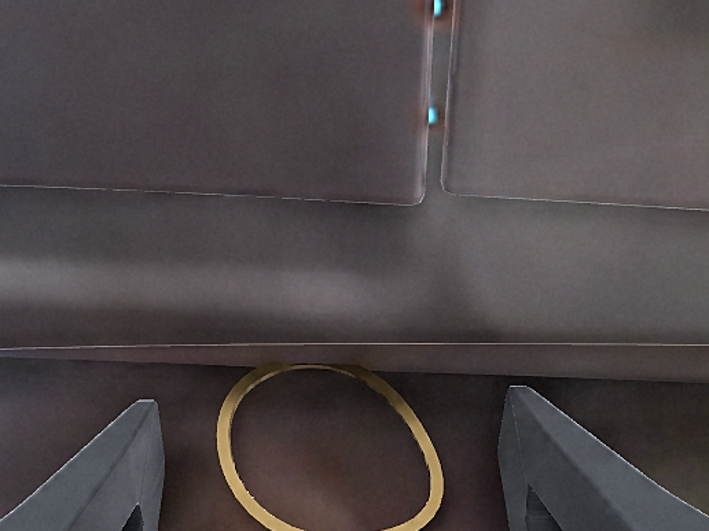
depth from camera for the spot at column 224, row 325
10.3 cm
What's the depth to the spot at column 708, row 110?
8.1 cm
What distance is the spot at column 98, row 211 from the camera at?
9.5 cm
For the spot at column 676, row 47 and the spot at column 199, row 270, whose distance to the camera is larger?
the spot at column 199, row 270
